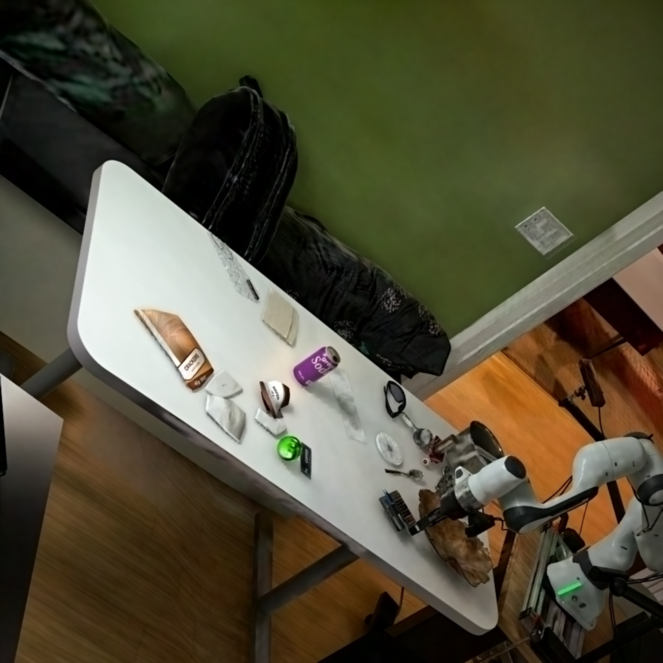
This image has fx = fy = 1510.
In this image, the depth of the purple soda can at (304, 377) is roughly thirteen feet.
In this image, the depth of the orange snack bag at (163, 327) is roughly twelve feet.
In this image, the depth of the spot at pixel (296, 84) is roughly fifteen feet.
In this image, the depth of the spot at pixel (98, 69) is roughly fourteen feet.
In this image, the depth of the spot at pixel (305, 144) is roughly fifteen feet.
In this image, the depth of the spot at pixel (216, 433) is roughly twelve feet.
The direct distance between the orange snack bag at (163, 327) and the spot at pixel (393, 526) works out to three feet.
